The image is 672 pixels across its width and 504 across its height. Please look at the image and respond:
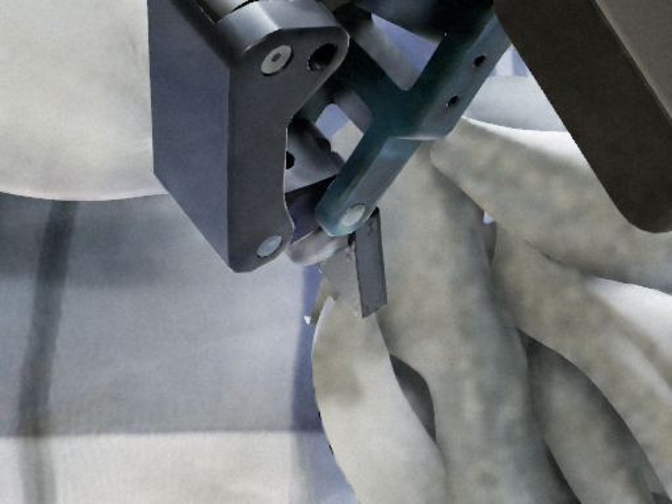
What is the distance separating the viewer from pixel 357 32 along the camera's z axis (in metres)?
0.327

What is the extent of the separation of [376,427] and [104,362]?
0.151 metres

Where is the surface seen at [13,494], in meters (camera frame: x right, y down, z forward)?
(-0.096, 0.072, 0.536)

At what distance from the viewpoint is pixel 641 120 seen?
0.641ft

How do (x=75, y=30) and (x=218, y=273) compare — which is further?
(x=218, y=273)

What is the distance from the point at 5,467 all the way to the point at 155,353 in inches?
2.20

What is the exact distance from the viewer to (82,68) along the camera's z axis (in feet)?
1.579

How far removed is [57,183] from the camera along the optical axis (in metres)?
0.498

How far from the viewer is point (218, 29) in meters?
0.281

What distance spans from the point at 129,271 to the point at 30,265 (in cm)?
3.4

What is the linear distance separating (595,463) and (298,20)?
0.614 feet

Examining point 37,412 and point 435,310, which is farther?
point 37,412

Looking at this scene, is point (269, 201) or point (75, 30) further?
point (75, 30)

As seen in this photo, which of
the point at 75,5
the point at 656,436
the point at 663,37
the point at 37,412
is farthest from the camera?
the point at 37,412

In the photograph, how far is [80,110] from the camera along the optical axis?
0.484 m

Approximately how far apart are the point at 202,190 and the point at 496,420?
0.452ft

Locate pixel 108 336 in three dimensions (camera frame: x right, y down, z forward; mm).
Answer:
(-70, 26, 553)

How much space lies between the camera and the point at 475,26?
0.306 m

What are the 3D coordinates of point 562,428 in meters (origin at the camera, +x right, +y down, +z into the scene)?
(0.055, 0.043, 0.442)

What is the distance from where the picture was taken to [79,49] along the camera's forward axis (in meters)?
0.481

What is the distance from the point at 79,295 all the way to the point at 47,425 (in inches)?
1.72

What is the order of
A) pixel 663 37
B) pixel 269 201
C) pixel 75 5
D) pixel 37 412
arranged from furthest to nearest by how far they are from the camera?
pixel 37 412
pixel 75 5
pixel 269 201
pixel 663 37

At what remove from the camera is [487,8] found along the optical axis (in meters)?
0.304
